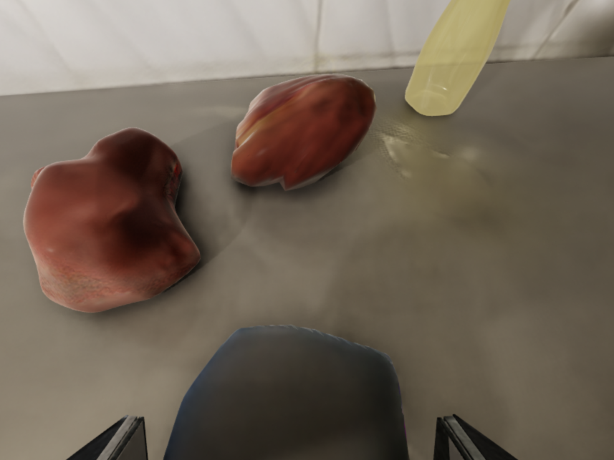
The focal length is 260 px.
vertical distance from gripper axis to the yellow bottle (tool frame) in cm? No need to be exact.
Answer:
up: 18 centimeters
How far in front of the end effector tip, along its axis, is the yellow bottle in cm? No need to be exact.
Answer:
12 centimeters
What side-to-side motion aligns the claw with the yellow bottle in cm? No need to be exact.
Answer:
right: 12 centimeters
